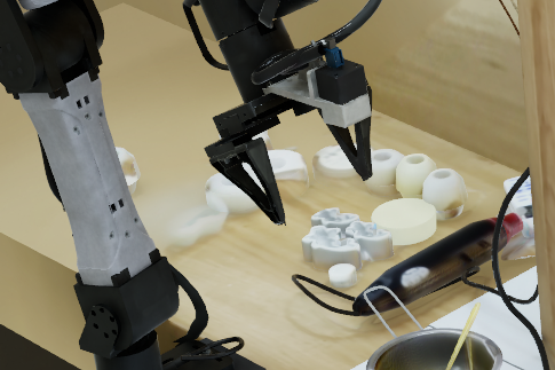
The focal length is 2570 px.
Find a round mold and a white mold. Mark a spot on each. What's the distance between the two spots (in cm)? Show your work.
Round mold: pixel (444, 190), depth ≈ 274.3 cm
White mold: pixel (372, 245), depth ≈ 269.1 cm
Offset in the image plane ≈ 9.6 cm
Depth offset = 274.3 - 269.1 = 5.2 cm
Total distance = √(offset in the image plane² + depth offset²) = √(9.6² + 5.2²) = 10.9 cm
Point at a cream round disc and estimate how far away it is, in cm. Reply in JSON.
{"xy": [410, 213], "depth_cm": 274.0}
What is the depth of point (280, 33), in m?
2.124
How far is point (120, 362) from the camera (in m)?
2.409
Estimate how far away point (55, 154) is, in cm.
233.4
